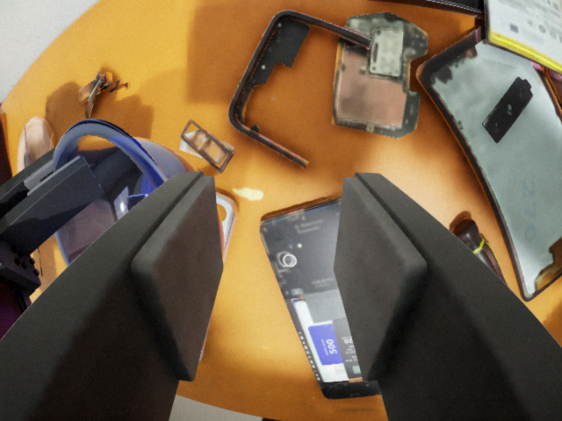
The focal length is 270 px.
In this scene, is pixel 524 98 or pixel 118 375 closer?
pixel 118 375

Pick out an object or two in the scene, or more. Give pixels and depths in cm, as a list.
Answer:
- small black bracket (516,96): 10.1 cm
- sim tray (196,144): 17.0 cm

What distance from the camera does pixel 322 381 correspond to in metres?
0.185

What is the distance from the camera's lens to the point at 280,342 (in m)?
0.193

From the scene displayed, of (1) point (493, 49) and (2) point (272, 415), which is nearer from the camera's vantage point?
(1) point (493, 49)

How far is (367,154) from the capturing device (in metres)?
0.144

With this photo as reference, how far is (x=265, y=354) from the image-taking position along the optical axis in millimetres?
201

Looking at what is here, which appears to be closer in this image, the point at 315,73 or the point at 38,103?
the point at 315,73

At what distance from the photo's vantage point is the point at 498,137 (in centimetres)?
11.1

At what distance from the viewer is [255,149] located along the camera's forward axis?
16.1 cm

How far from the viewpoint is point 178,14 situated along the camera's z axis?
0.150 metres

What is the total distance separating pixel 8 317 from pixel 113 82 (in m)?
0.191

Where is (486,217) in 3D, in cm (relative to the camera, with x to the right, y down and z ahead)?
(12.5, 0.5, 13.1)

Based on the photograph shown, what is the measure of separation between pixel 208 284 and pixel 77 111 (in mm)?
258

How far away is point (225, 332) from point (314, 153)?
159 mm

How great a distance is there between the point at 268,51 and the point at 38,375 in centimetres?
16.7

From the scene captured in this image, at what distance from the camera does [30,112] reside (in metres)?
0.228

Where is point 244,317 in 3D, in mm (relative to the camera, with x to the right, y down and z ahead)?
(-28, 82, 196)
